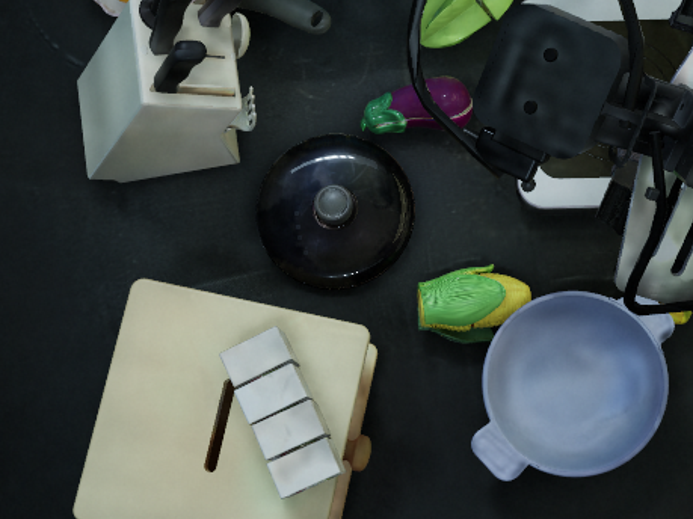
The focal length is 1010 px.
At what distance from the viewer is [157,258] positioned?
74.4 centimetres

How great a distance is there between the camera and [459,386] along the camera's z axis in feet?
2.316

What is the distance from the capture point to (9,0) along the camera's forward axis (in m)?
0.796

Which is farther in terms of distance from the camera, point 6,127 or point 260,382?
point 6,127

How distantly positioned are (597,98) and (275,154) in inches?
16.22

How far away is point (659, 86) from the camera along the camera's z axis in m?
0.377

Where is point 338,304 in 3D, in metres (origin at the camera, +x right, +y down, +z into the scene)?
(-0.005, 0.032, 0.726)

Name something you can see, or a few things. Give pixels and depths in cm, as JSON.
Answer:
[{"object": "toy kitchen knife", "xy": [165, 21], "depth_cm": 60.3}, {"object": "pot lid", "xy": [337, 224], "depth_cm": 71.9}, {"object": "blue pot", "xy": [586, 396], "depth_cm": 69.3}]

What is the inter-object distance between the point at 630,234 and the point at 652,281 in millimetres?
25

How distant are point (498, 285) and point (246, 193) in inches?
7.91

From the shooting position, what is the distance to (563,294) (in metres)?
0.658

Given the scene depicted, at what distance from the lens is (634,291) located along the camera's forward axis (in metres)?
0.389

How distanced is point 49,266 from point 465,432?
0.326 meters

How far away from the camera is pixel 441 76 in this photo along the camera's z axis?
0.754 meters

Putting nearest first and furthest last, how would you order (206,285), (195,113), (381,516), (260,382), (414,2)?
(414,2), (260,382), (195,113), (381,516), (206,285)

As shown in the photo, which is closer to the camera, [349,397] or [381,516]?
[349,397]

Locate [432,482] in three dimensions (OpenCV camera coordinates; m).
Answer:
(0.060, 0.155, 0.694)

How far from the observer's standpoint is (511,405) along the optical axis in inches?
27.17
